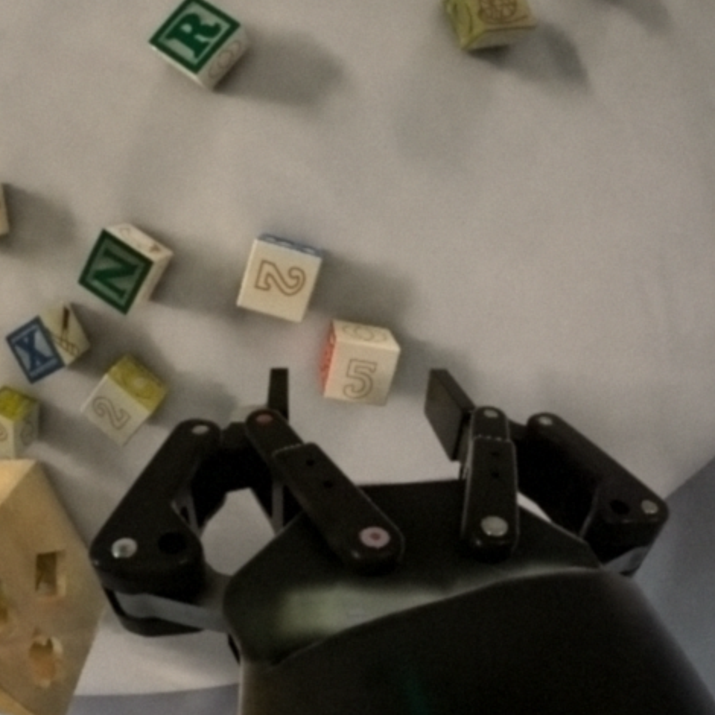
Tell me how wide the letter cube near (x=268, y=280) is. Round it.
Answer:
3 cm
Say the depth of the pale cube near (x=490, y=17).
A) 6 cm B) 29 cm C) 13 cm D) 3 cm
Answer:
C)
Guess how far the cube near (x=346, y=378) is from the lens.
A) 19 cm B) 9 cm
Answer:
A)
